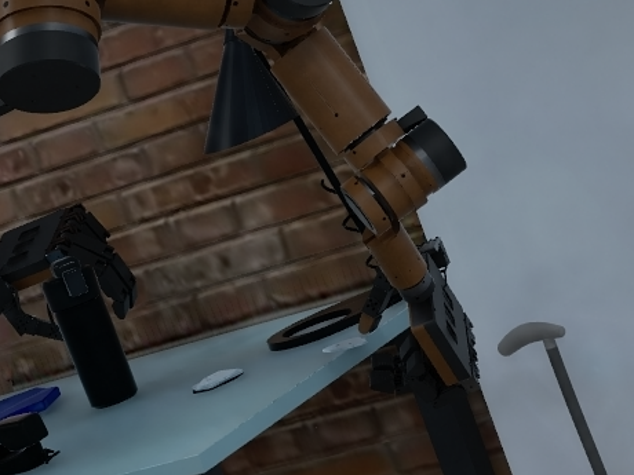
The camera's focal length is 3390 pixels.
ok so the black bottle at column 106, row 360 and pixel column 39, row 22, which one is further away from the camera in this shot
The black bottle at column 106, row 360.
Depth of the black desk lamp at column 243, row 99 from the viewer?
14.9 ft.
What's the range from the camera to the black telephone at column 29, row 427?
14.2 ft.
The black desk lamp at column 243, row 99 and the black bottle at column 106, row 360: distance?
1.3 ft.
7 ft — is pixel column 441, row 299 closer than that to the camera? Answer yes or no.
No.
